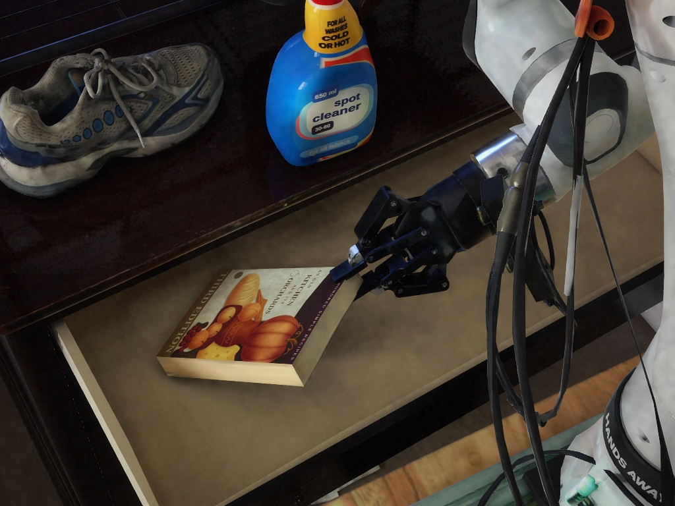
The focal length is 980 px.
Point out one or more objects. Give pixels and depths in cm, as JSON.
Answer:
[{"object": "sneaker", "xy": [60, 130], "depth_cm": 99.2}, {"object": "book", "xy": [294, 318], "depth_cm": 97.0}, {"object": "blue spray bottle", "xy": [315, 110], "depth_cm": 101.0}, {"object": "black metal shoe rack", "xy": [64, 45], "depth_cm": 97.0}]

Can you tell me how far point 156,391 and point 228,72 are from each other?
38.5 cm

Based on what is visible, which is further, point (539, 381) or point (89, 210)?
point (539, 381)

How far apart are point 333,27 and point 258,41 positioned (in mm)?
268

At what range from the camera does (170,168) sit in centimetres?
107.2

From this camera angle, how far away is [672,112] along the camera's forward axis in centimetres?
53.1

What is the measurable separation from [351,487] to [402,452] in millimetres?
112

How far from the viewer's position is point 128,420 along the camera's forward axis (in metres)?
1.026

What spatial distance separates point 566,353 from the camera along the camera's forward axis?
24.68 inches

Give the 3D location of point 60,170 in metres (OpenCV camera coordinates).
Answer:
(-0.288, -0.086, 1.019)

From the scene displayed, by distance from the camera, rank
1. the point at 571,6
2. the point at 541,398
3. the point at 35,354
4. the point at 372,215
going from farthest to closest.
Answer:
the point at 541,398
the point at 571,6
the point at 35,354
the point at 372,215

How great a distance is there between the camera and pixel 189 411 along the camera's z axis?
103.5cm

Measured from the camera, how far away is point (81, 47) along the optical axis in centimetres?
98.0

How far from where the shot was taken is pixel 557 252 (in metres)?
1.177

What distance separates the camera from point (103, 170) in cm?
106.7

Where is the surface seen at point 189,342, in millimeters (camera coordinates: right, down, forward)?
(-156, 94, 1034)

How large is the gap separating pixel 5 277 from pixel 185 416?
0.762 feet

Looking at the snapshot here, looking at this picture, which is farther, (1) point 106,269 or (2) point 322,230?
(2) point 322,230
